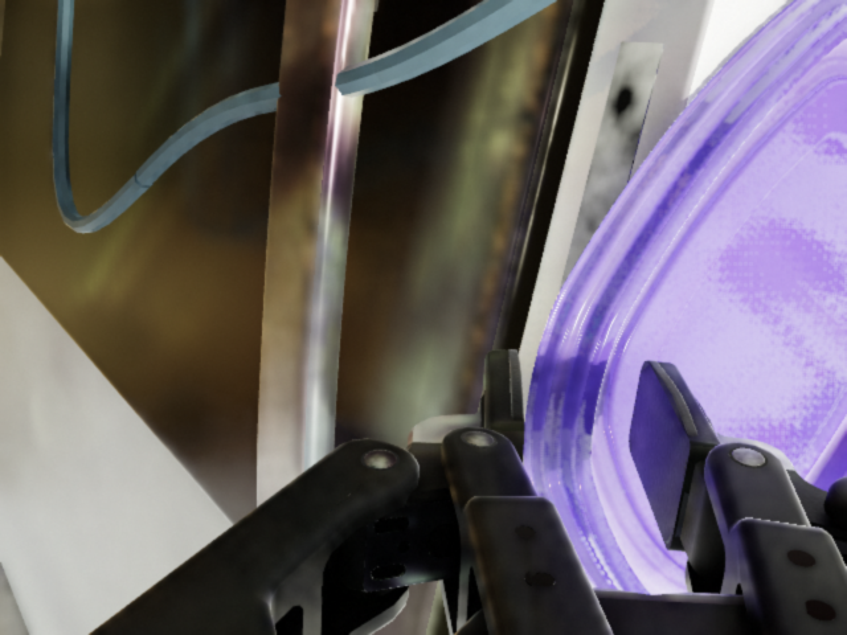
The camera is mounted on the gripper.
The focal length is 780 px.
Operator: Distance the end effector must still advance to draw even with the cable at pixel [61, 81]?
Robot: Approximately 300 millimetres.
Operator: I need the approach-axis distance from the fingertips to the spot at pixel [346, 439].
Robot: Around 94 millimetres to go.
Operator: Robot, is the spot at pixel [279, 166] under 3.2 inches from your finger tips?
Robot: No
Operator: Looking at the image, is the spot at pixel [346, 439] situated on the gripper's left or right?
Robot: Left, judging by the image.
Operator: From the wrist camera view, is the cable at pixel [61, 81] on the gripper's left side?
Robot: Yes
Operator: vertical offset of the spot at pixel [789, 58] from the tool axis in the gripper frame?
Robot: You'd move 67 millimetres up.
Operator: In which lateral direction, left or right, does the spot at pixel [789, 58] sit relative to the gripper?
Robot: Right!
